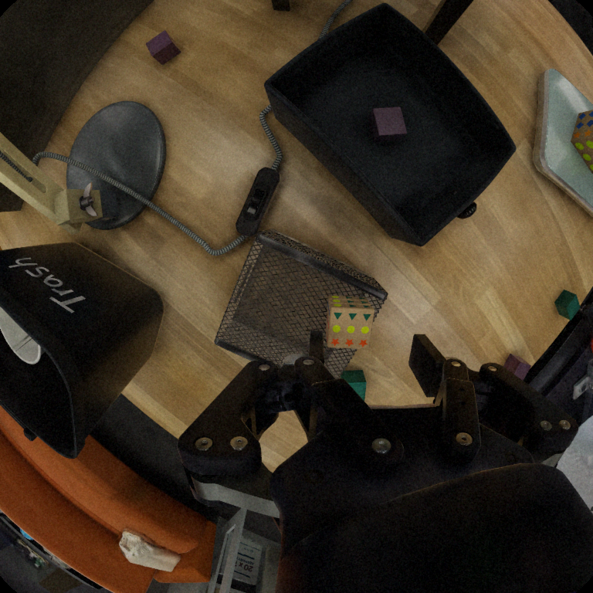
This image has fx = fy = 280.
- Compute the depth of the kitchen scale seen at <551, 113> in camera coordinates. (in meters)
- approximately 0.171 m
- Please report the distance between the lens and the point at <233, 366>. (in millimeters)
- approximately 301 mm
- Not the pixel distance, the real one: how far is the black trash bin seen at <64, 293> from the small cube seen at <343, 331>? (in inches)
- approximately 8.5 in
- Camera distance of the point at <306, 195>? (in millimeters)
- approximately 247 mm
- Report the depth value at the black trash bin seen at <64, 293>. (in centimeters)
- approximately 16.8 cm
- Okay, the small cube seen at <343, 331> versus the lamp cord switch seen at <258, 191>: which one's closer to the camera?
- the small cube
